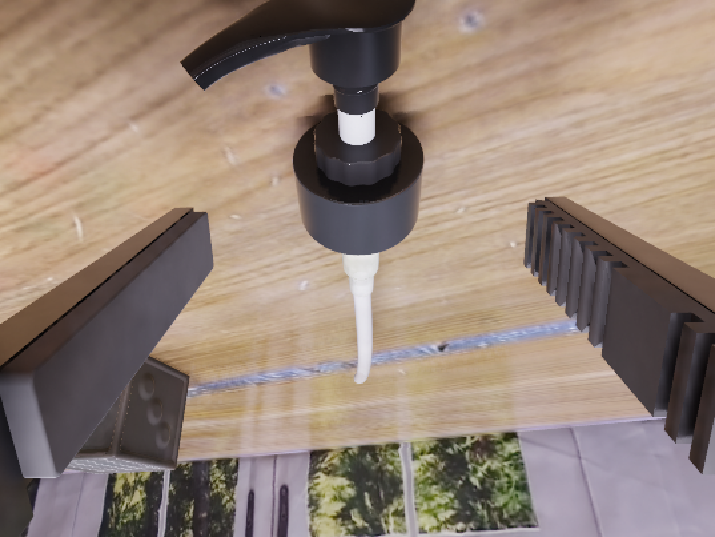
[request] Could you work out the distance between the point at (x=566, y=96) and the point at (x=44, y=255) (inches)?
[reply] They're about 7.1 in apart.
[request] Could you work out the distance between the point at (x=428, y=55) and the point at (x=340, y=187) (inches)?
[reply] They're about 1.4 in apart.
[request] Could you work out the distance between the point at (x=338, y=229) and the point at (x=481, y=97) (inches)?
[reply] They're about 1.8 in apart.
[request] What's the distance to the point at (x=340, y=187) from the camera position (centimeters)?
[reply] That's 10.9 cm.
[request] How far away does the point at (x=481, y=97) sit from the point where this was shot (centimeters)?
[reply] It's roughly 12.0 cm from the lens.
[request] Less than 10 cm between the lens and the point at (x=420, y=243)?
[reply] no
